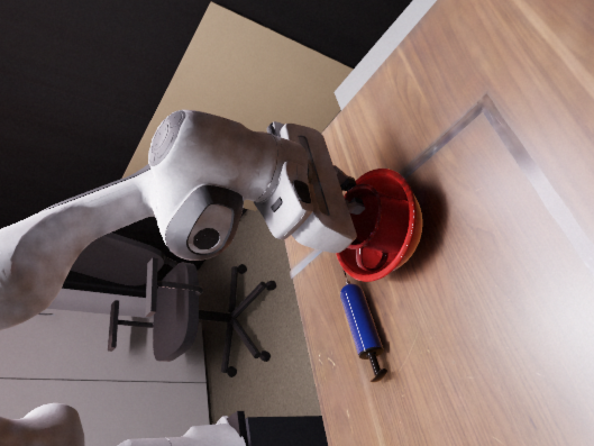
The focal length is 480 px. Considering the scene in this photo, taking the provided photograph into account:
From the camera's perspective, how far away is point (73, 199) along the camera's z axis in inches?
24.09

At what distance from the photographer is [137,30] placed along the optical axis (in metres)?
1.87

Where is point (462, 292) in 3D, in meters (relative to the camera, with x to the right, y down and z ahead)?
(0.204, 0.086, 0.603)

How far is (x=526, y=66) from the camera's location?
59.0 centimetres

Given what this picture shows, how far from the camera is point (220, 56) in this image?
79.19 inches

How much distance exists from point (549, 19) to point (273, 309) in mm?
2137

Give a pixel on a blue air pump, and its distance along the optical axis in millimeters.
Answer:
[367,347], 671 millimeters

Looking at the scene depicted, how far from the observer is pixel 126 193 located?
24.72 inches

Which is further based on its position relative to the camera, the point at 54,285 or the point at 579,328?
the point at 54,285

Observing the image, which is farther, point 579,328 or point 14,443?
point 14,443

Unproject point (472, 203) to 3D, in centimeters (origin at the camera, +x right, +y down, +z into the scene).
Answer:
(22.2, -2.4, 61.5)

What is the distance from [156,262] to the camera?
2193 millimetres

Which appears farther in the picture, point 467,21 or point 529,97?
point 467,21

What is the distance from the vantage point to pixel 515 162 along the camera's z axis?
577 mm

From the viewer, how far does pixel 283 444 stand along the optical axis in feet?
3.15

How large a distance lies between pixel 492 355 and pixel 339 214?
239 millimetres

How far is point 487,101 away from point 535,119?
0.07 m

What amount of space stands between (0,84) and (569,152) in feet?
7.00
